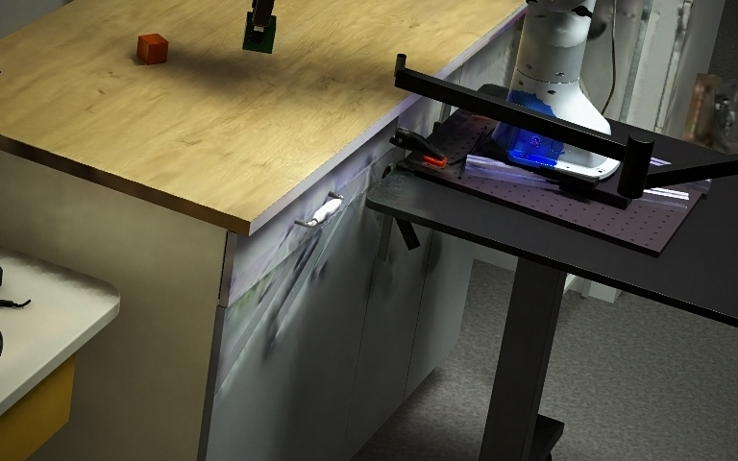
What distance separates point 472,234 from the camera?
355 cm
In this photo, does point 191,37 lie less than 900 cm from the point the shot was taken from? True or false?
true
How far does point 192,86 lie from the point of view of this shot?
369 cm
Compute the depth of point 519,262 in camera coordinates.
386 cm
Depth estimate for point 520,255, please.
353 cm
What's the as-the-crow-flies distance from point 733,320 to point 307,206?
71 cm
depth of point 307,206
355 cm
the camera and point 733,320 less than 200 cm apart? True or false?
false
